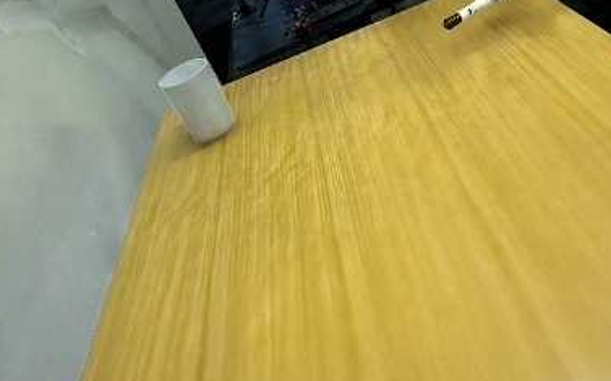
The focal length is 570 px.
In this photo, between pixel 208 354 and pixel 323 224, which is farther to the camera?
pixel 323 224

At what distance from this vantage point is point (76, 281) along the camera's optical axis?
987 mm

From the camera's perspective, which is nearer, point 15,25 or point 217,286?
point 217,286

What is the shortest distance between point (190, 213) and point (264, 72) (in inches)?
16.90

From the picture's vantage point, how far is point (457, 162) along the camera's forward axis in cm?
68.8

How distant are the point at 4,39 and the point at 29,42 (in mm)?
83

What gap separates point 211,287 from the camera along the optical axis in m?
0.689

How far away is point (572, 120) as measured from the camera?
0.664 m

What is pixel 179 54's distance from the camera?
2.093m

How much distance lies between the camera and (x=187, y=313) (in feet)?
2.198

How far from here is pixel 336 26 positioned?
1323 millimetres

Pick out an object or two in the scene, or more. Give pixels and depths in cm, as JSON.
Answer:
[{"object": "white mug", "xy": [211, 119], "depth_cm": 97.2}, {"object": "whiteboard marker", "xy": [469, 8], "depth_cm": 86.0}]

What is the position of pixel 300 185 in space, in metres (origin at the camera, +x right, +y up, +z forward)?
(-0.006, 0.007, 0.784)

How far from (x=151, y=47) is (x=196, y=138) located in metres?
0.948

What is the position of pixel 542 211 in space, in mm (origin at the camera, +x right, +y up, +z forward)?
(240, -21, 574)

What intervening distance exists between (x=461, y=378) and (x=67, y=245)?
757 millimetres

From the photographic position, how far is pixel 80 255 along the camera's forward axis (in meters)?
1.025
